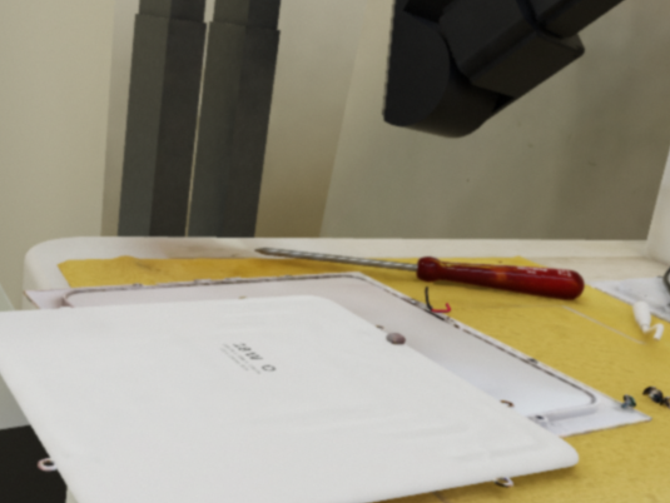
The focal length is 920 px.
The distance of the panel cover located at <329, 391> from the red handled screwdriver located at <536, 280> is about 25.8 cm.
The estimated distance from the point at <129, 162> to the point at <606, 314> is 59.3 cm.
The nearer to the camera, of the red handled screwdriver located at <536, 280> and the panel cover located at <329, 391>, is the panel cover.
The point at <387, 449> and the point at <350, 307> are 18.0 cm apart.
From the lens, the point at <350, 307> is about 51.2 cm away.
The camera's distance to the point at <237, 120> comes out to 101.4 cm.
